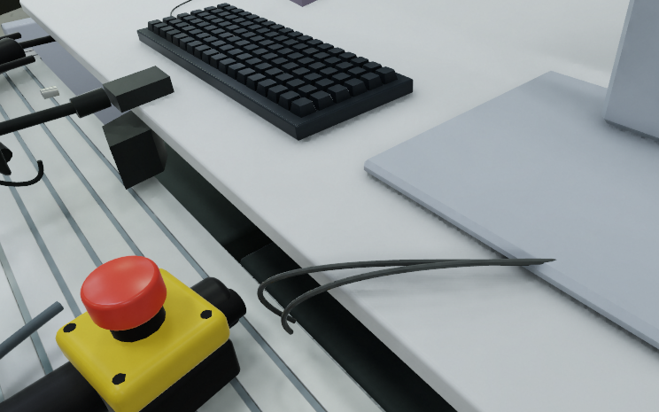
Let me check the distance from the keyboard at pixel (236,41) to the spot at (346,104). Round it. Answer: About 20 centimeters
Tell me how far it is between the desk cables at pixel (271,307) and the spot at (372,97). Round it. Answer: About 22 centimeters
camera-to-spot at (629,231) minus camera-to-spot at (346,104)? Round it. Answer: About -16 centimeters
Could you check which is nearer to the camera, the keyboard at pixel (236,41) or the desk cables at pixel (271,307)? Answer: The desk cables
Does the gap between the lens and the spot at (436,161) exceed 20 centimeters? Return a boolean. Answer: True
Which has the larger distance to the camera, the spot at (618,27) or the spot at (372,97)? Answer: The spot at (618,27)
